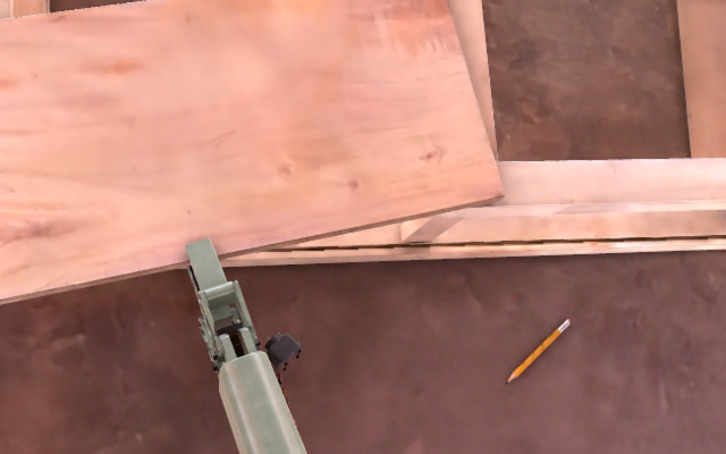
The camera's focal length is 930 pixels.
Camera distance of the spot at (281, 70)?
Options: 0.873 m | 5.414 m | 1.604 m | 2.947 m
0.873 m
From the camera, how far is the yellow pencil at (540, 349)?
Options: 1.202 m | 0.613 m | 0.437 m | 0.858 m
1.202 m
From this vantage point, how far off is the spot at (136, 89)?
Options: 1.739 m | 3.600 m | 0.840 m
0.840 m
Can you measure the spot at (112, 200) to the yellow pencil at (540, 349)?
Options: 0.312 m | 0.620 m
0.620 m
